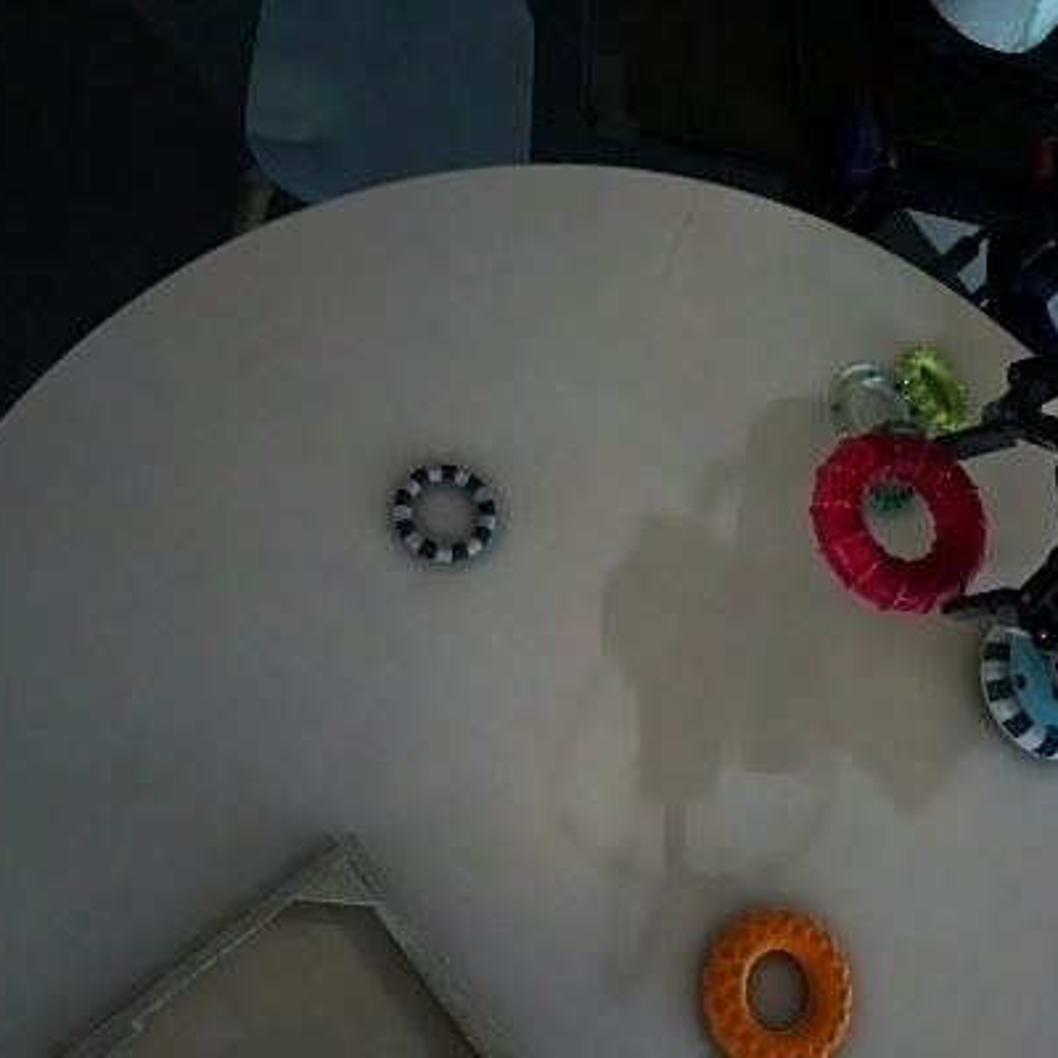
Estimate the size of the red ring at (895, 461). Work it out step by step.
True size ≈ 9.1 cm
Edges: (822, 465), (974, 576)
Apparent size = √((974 - 822)² + (576 - 465)²) = 188 px
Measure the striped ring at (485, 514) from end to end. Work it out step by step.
True size ≈ 5.9 cm
Edges: (394, 511), (494, 511)
Apparent size = 494 - 394 = 100 px
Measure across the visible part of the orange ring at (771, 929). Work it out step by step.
True size ≈ 8.6 cm
Edges: (703, 982), (849, 982)
Apparent size = 849 - 703 = 146 px
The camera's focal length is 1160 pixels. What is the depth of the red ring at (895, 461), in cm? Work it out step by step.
Distance = focal length · true size / apparent size = 1160 · 9.1 / 188 = 56.1 cm
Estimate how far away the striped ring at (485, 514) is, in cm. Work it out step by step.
Distance = focal length · true size / apparent size = 1160 · 5.9 / 100 = 68.4 cm
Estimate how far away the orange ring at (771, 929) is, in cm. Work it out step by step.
Distance = focal length · true size / apparent size = 1160 · 8.6 / 146 = 68.3 cm
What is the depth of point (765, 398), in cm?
80.1
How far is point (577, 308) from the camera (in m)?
0.77
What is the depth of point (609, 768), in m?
0.68
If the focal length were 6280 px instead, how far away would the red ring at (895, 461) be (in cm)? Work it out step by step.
Distance = focal length · true size / apparent size = 6280 · 9.1 / 188 = 304.0 cm
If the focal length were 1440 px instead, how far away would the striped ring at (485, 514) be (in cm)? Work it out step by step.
Distance = focal length · true size / apparent size = 1440 · 5.9 / 100 = 85.0 cm
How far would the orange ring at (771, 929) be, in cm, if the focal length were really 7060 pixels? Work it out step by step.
Distance = focal length · true size / apparent size = 7060 · 8.6 / 146 = 415.9 cm
